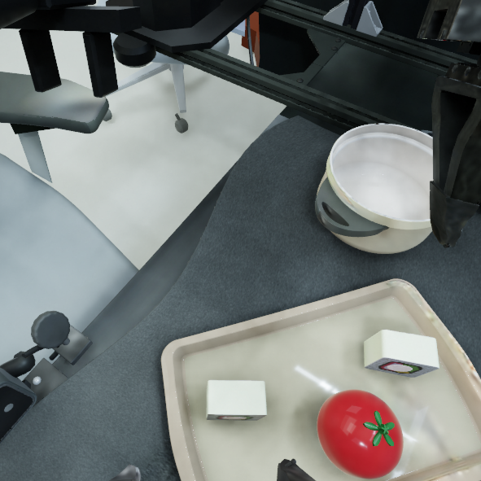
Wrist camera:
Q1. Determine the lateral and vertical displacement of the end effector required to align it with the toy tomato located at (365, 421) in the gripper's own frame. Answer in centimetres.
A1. right by 9.4 centimetres, then down by 1.4 centimetres

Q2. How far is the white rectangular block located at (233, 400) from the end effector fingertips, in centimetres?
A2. ~8.1 centimetres

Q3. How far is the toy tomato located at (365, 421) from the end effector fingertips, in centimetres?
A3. ~11.4 centimetres

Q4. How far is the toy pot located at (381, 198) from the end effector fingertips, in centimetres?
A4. ~30.6 centimetres

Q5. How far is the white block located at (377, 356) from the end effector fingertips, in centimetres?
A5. ~15.8 centimetres

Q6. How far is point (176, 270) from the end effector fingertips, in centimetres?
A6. ~19.1 centimetres

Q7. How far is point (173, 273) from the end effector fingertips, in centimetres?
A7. ~18.9 centimetres

